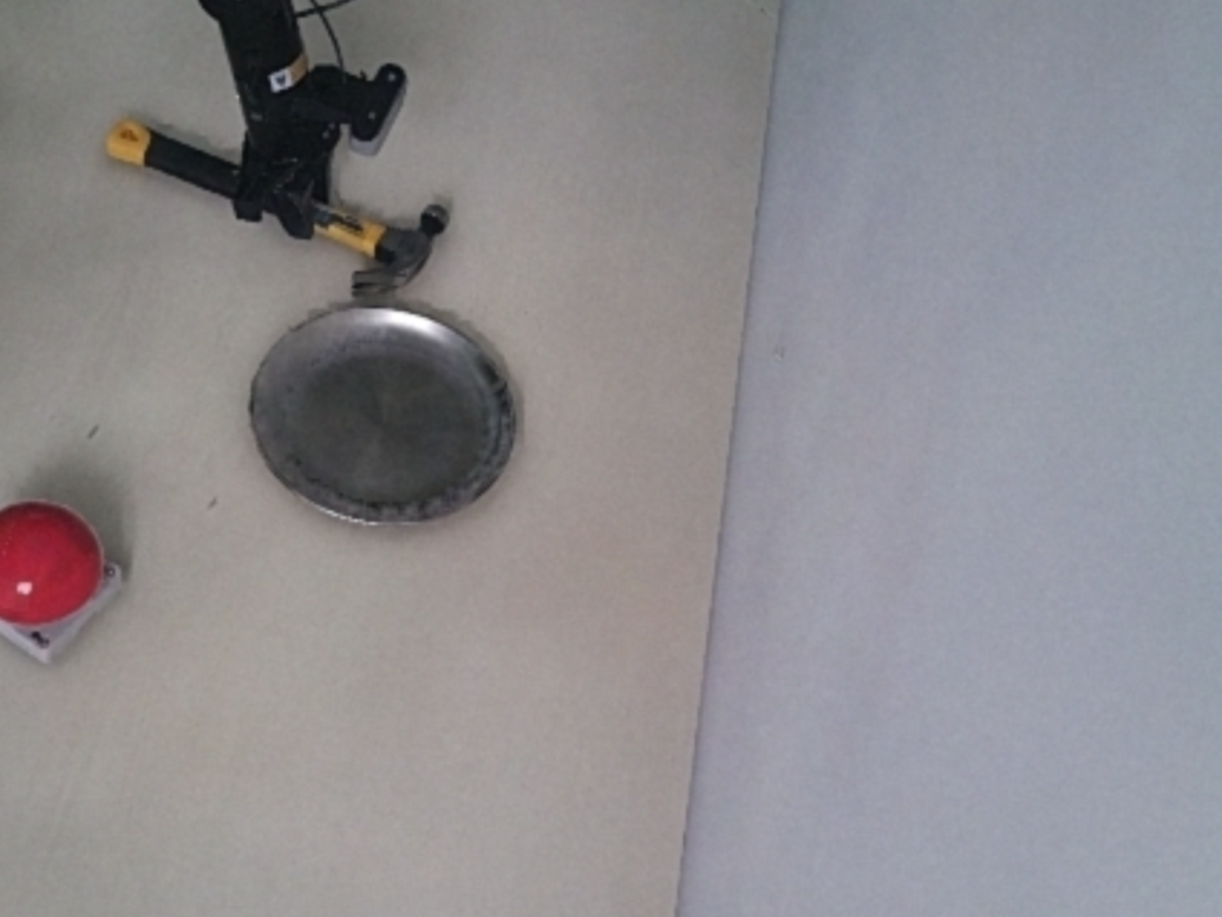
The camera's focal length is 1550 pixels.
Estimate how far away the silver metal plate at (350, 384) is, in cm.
117.8
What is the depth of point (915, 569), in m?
0.70
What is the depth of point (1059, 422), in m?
0.57
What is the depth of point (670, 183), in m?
1.35
